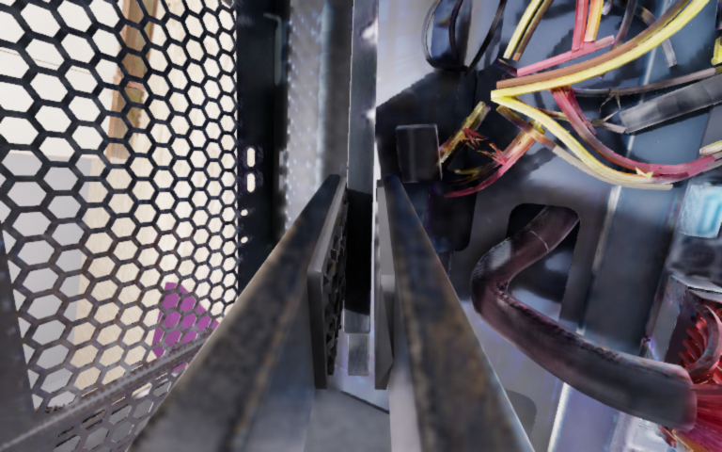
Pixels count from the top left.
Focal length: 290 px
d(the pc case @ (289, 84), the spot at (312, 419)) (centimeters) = 20
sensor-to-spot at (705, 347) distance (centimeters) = 8
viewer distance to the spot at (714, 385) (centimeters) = 7
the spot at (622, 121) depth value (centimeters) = 11
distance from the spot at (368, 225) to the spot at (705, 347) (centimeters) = 10
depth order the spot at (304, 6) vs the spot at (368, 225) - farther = spot at (304, 6)
